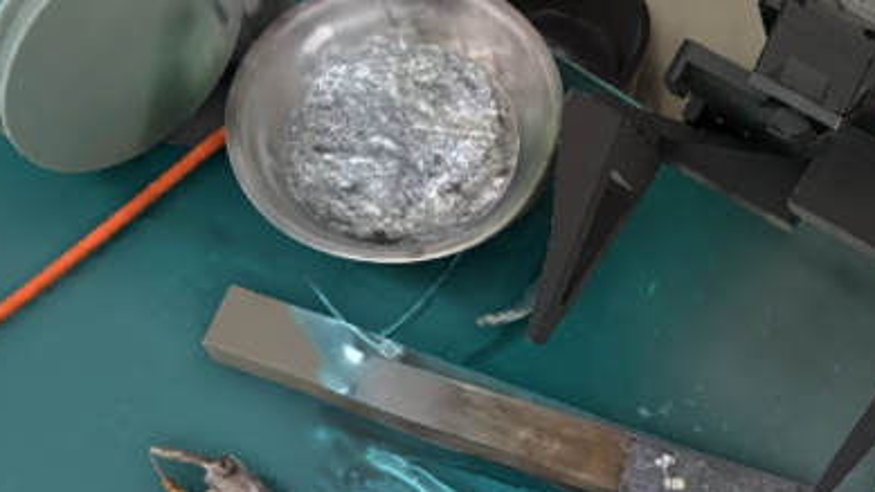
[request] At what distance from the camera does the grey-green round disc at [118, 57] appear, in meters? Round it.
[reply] 0.50 meters
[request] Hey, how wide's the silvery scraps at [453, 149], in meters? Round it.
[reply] 0.10 meters
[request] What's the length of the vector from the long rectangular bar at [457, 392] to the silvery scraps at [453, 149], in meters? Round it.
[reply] 0.11 meters
